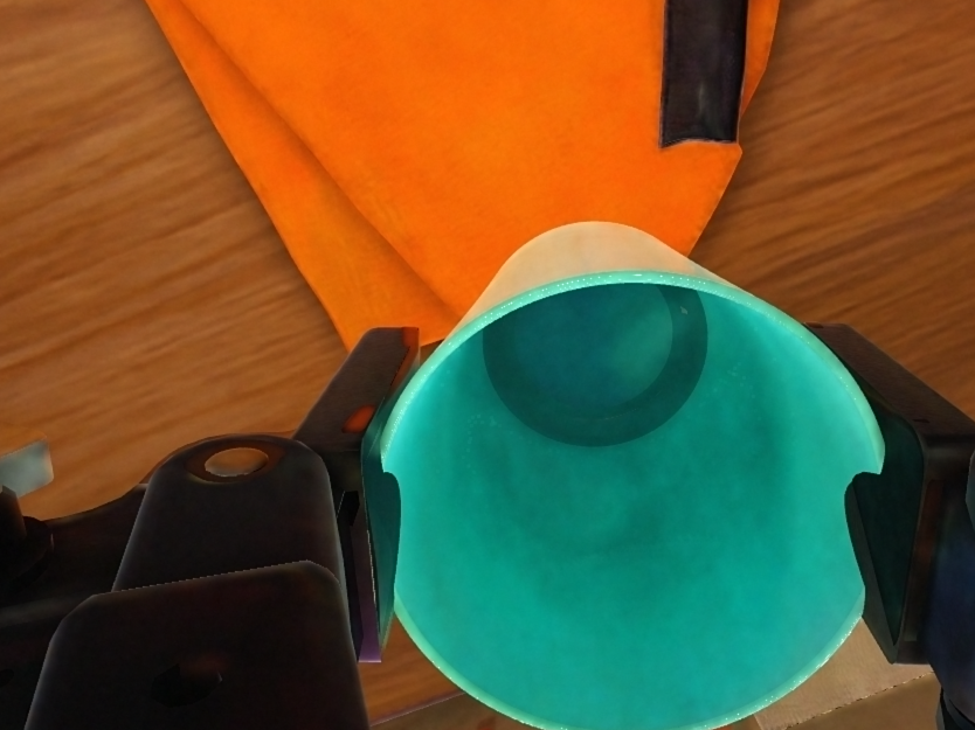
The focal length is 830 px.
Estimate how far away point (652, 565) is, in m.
0.108
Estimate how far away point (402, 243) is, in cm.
20.9
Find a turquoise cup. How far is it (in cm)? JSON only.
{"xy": [579, 585], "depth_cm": 10.5}
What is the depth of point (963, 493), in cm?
6.5
